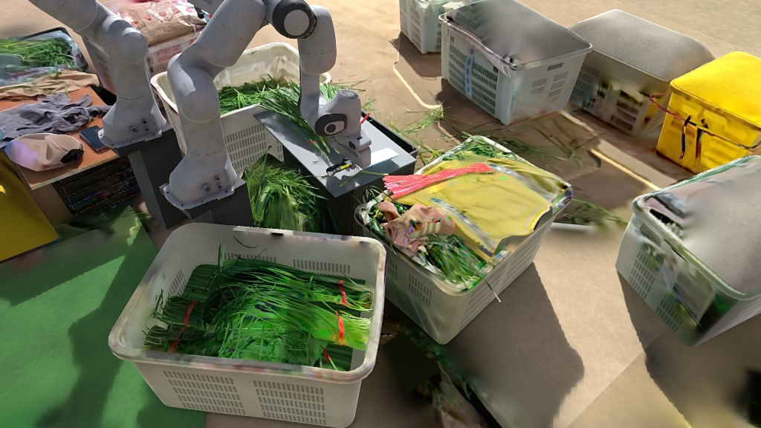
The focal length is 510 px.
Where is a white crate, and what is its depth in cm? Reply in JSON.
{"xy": [462, 305], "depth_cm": 155.9}
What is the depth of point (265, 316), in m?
1.434
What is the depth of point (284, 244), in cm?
158.2
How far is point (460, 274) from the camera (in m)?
1.468
